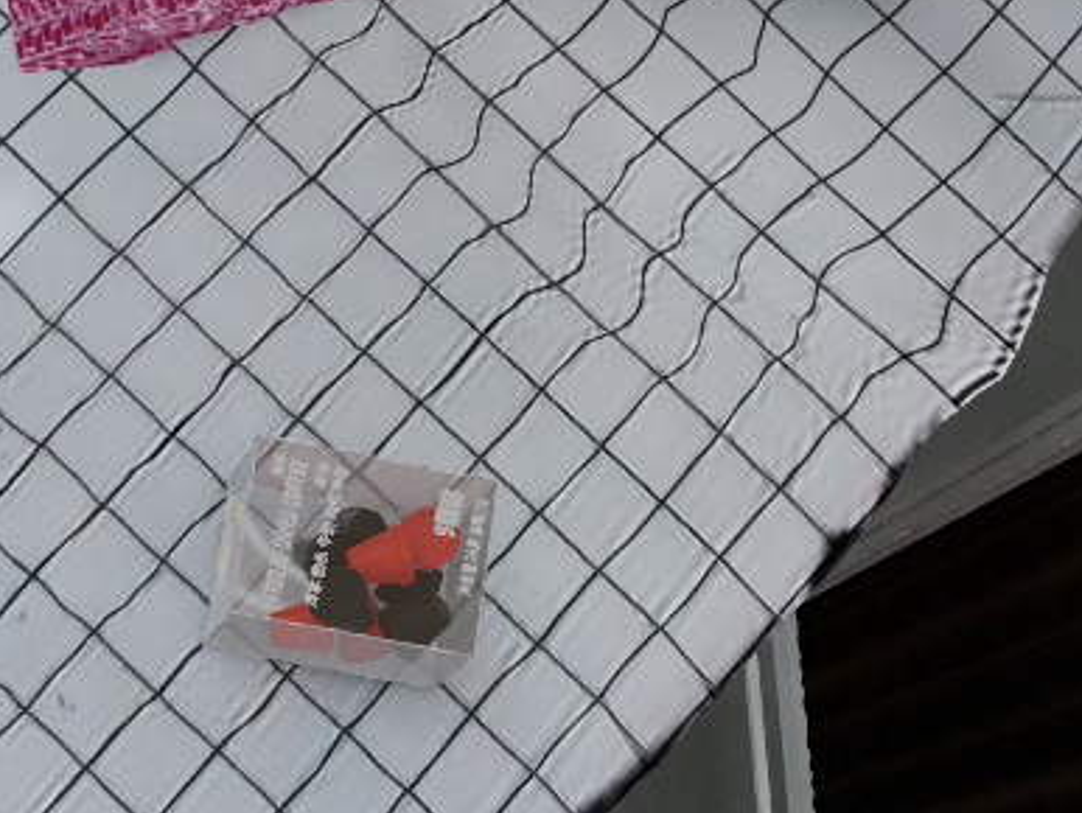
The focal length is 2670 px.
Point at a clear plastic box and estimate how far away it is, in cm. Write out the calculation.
Position in the image: (405, 550)
Edge pixels: (219, 538), (484, 586)
Apparent span = sqrt((484 - 219)^2 + (586 - 538)^2) = 269 px
Actual span ≈ 12.3 cm
Distance = focal length * actual span / apparent span = 2670 * 12.3 / 269 = 122.1 cm
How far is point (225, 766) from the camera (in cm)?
121.7
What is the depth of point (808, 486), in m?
1.308
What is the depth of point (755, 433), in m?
1.309
